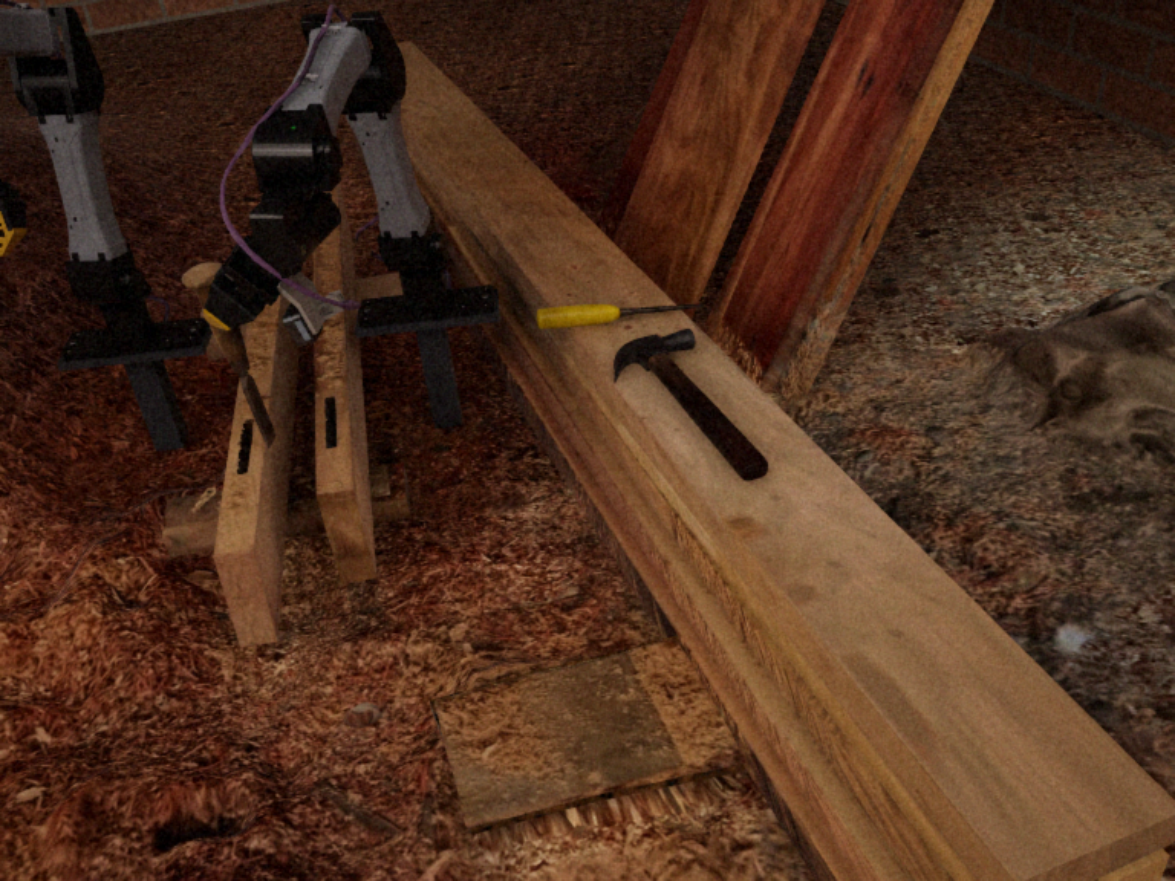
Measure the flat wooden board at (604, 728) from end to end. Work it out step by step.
Real span ≈ 28.8 cm
Endpoints: (451, 766), (714, 702)
Span in the image = √((714 - 451)² + (766 - 702)²) = 271 px
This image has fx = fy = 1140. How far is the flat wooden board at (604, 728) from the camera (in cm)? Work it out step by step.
Distance from the camera = focal length · real span / span in the image = 1140 · 28.8 / 271 = 121.2 cm
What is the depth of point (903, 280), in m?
2.035
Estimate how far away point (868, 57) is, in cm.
167.2
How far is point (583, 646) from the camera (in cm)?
137.6
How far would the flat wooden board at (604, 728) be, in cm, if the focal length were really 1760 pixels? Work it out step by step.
Distance from the camera = focal length · real span / span in the image = 1760 · 28.8 / 271 = 187.0 cm
